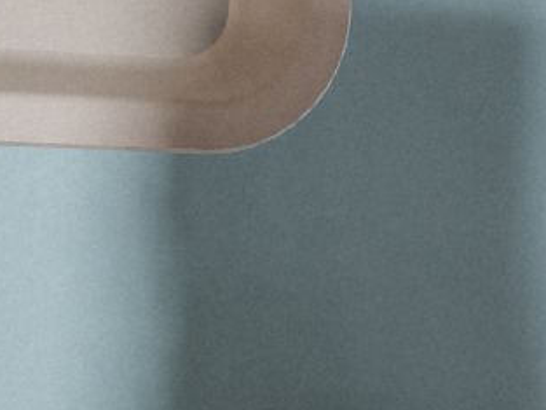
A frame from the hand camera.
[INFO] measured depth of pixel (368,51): 0.11 metres
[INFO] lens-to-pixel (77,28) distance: 0.11 metres
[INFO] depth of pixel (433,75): 0.11 metres
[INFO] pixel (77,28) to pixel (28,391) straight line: 0.03 metres
